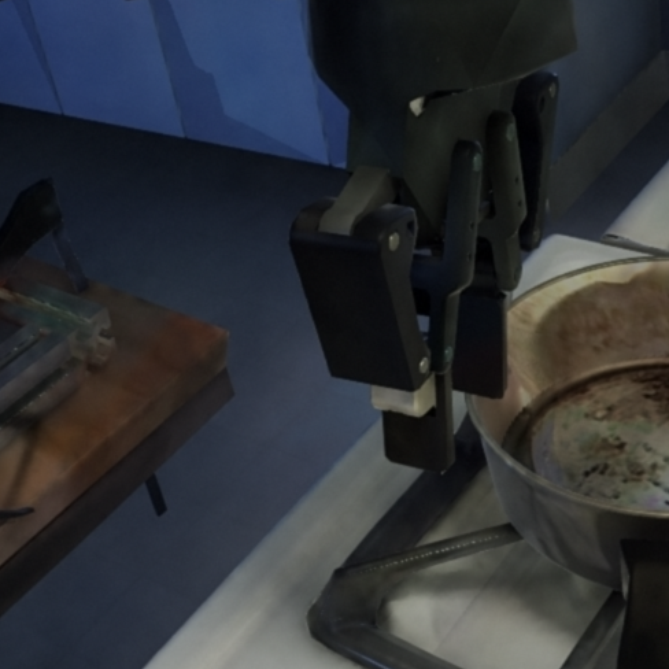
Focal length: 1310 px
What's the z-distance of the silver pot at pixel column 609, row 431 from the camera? 579 mm
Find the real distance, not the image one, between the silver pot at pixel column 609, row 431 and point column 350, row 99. 274 mm
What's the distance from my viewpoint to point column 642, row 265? 586 mm
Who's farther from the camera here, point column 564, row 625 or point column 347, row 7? point column 564, row 625
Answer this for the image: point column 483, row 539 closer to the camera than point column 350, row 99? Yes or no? no
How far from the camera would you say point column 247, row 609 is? 562 mm
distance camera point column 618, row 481 554 mm
